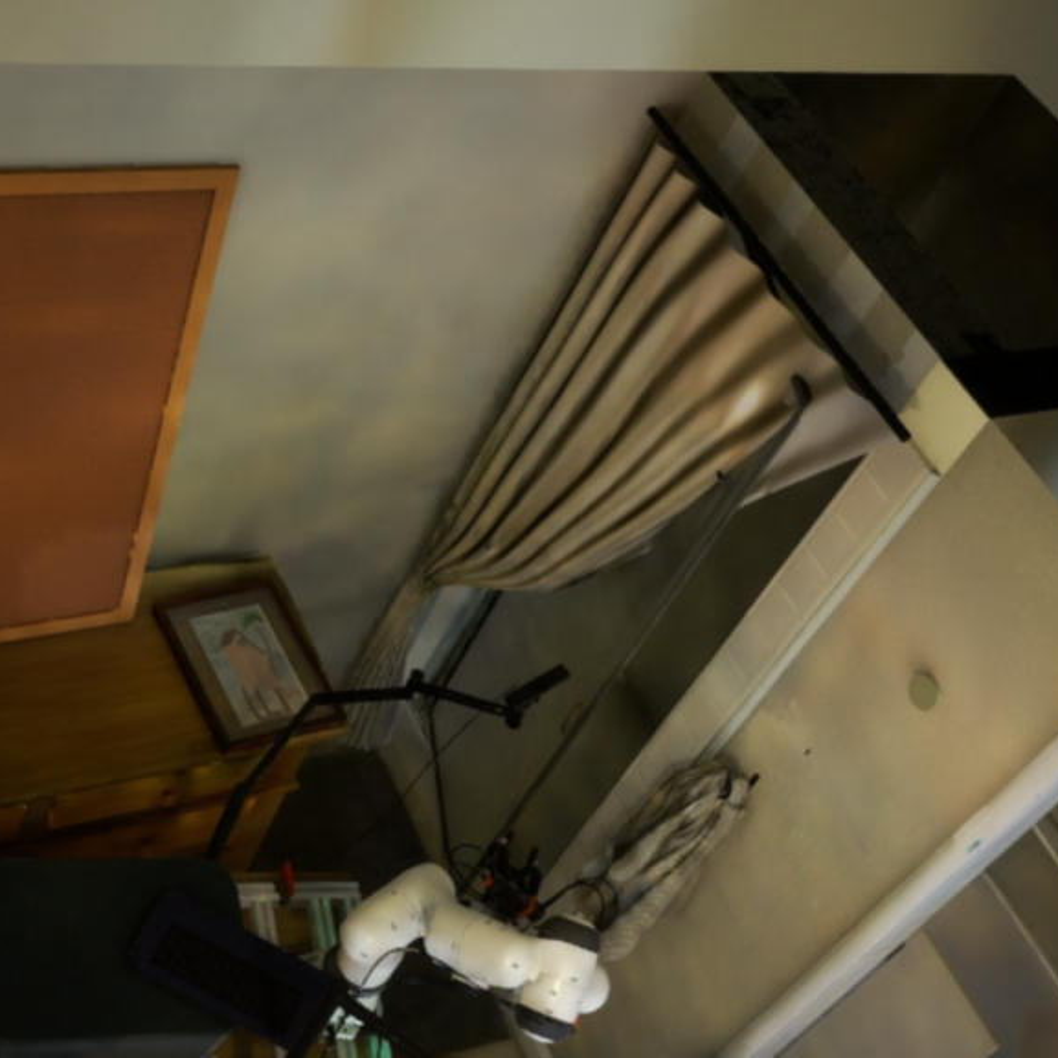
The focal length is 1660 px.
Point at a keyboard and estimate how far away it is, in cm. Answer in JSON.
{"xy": [274, 1007], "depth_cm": 304.3}
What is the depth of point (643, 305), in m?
3.275
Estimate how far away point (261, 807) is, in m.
3.828
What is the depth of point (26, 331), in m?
2.922
